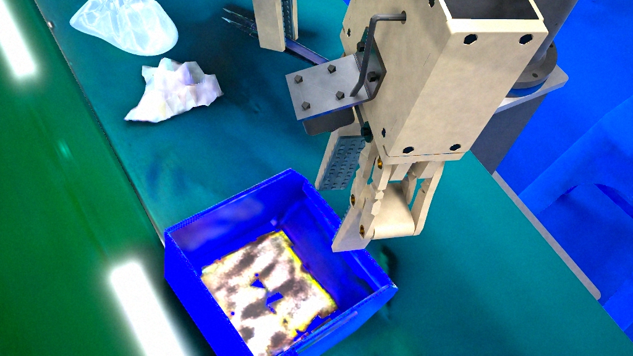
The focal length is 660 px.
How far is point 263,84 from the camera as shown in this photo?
0.597m

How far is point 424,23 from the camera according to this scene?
247 millimetres

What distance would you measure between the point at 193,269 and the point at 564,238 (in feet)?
4.292

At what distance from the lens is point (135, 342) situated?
1.434ft

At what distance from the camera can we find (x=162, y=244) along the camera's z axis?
0.483 meters

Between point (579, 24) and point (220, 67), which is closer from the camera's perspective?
point (220, 67)

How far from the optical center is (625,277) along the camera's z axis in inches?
59.24

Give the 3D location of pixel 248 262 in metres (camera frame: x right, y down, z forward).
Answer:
(-0.050, 0.061, 0.482)

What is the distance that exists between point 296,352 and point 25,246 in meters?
0.210

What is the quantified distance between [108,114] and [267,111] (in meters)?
0.133

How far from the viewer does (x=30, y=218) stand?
1.557 ft

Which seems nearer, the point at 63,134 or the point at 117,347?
the point at 117,347

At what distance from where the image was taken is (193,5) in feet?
2.103

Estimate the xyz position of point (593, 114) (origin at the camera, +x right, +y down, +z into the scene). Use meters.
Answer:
(0.758, -0.175, 1.815)

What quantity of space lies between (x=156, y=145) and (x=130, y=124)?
29mm

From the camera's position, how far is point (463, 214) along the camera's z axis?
554 millimetres

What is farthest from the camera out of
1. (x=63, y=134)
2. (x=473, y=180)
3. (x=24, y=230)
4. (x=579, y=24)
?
(x=579, y=24)
